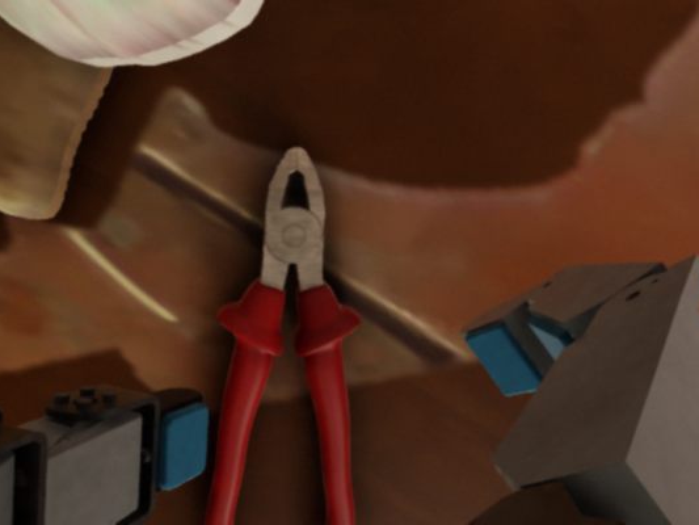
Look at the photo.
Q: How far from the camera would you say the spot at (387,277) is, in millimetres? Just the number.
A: 244
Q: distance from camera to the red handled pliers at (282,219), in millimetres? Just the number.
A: 214
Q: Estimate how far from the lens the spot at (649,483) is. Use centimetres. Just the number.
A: 6.1
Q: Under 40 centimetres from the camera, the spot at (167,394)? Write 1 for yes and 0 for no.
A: 1
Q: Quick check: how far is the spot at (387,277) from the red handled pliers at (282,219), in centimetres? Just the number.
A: 5.6
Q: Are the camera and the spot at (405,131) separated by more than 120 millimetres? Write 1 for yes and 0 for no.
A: 1
